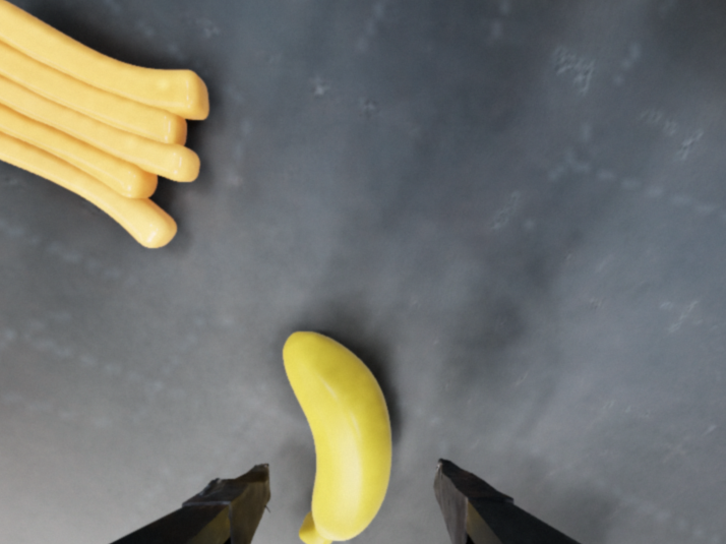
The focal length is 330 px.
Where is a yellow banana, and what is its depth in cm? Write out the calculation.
Position in the image: (339, 511)
Endpoints: (332, 338), (350, 538)
Size in the image = sqrt((350 - 332)**2 + (538 - 338)**2) = 201 px
Real size ~ 7.4 cm
Depth = focal length * real size / size in the image = 330 * 7.4 / 201 = 12.1 cm
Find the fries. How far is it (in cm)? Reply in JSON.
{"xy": [84, 123], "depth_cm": 9.9}
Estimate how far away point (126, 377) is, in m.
0.14
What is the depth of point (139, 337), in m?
0.13
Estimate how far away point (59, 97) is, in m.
0.10
